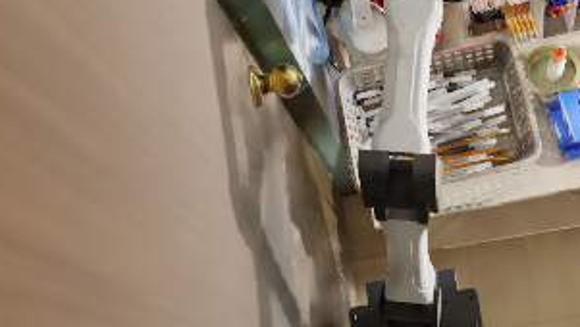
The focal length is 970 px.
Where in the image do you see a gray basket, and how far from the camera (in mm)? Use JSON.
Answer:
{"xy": [525, 154], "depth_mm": 1487}

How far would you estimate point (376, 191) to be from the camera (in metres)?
1.134

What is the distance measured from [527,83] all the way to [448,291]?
34.3 cm

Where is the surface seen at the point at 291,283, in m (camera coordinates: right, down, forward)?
(0.004, 0.177, 1.437)

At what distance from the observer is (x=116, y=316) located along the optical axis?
721mm

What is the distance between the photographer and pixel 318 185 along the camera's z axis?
1.913m

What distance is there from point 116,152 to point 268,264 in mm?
542

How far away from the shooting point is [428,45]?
1.101m

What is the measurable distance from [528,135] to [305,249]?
0.416 metres

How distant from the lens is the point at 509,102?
153.3cm

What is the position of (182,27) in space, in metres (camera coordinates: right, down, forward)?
(-0.114, -0.146, 1.058)

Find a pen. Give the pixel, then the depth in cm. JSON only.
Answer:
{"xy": [444, 97], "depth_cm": 154.1}

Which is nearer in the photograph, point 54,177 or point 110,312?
point 54,177

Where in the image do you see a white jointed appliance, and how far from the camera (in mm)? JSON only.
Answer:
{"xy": [369, 24], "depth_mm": 1535}

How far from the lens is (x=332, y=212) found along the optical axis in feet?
6.718

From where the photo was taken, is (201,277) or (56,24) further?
(201,277)

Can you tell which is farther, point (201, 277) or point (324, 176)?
point (324, 176)

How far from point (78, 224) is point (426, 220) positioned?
576 mm

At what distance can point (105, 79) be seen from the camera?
0.786m

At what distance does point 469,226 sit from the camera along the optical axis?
204.4cm
